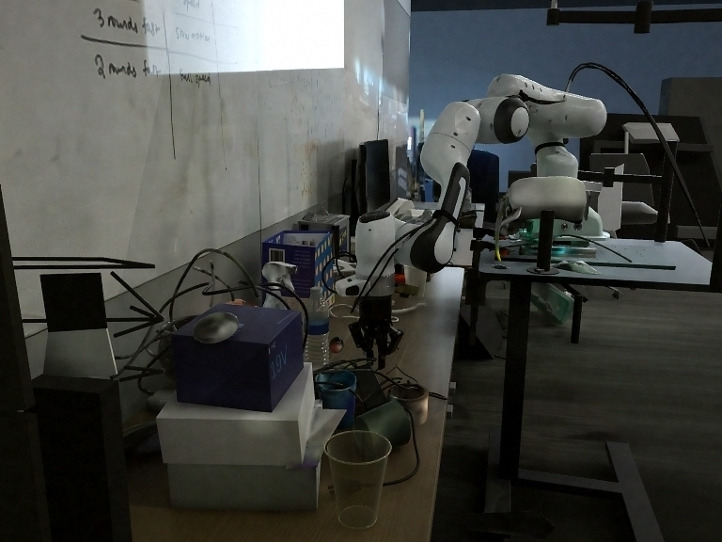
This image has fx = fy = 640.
From the lens, the white carton @ (280,432) is about 916 mm away.
In this photo, of the spray bottle @ (277,268) and the small violet carton @ (227,371), the more distant one is the spray bottle.
Of the shiny flattened ellipsoid @ (216,324) and the surface at (719,281), the one with the larger depth is the surface at (719,281).
